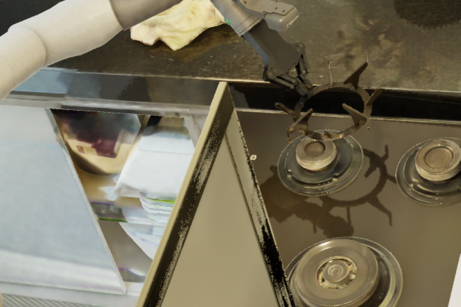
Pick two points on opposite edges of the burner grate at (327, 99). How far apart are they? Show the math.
True size ~ 17.5 cm
Opposite edges: (281, 110), (381, 87)
Size in pixels = sqrt((381 - 281)**2 + (110 - 87)**2) = 103 px
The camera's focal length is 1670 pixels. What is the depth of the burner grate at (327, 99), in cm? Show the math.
Distance = focal length * true size / size in pixels = 1670 * 17.5 / 103 = 283.7 cm
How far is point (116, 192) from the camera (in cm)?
352.7
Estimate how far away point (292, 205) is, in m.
2.82
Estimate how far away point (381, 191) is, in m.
2.79
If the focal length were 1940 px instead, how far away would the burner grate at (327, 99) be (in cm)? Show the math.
Distance = focal length * true size / size in pixels = 1940 * 17.5 / 103 = 329.6 cm
